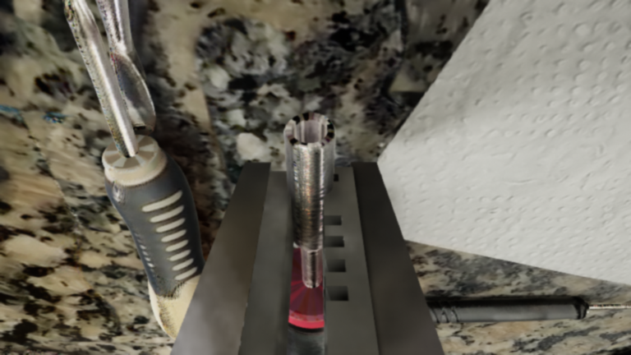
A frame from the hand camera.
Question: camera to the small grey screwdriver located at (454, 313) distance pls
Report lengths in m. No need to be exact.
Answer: 0.13

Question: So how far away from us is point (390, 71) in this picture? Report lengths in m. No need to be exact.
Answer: 0.08

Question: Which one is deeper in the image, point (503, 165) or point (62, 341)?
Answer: point (62, 341)

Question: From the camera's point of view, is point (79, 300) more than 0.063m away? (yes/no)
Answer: yes

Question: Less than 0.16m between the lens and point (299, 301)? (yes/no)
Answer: yes

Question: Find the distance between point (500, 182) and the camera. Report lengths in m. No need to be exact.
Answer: 0.10

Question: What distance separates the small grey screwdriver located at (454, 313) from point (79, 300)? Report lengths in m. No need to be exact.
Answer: 0.10

